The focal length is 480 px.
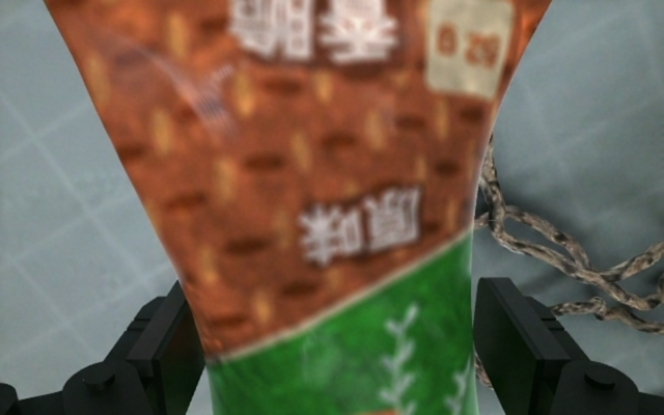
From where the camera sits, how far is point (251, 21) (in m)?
0.081

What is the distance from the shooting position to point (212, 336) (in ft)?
0.349

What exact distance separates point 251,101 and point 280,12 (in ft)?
0.054

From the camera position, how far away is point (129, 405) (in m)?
0.079

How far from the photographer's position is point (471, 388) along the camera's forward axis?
119mm

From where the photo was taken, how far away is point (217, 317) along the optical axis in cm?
10.1

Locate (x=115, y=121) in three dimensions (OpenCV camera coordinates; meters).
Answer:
(-0.039, -0.015, 0.087)

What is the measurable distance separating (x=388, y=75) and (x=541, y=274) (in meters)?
0.172

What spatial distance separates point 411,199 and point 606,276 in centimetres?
13.8

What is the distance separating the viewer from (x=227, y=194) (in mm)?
86

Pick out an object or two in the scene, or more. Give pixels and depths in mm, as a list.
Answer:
- tangled beige rope [569,267]: 190 mm

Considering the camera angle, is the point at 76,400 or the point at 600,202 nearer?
the point at 76,400

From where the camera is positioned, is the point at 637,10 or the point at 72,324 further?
the point at 72,324

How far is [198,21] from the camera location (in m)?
0.080

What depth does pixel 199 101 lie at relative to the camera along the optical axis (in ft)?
0.264

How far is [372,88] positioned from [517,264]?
0.164 meters

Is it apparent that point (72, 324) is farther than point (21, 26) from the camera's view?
Yes

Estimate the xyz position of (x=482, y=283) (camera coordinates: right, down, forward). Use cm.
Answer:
(3.9, 2.0, 12.4)
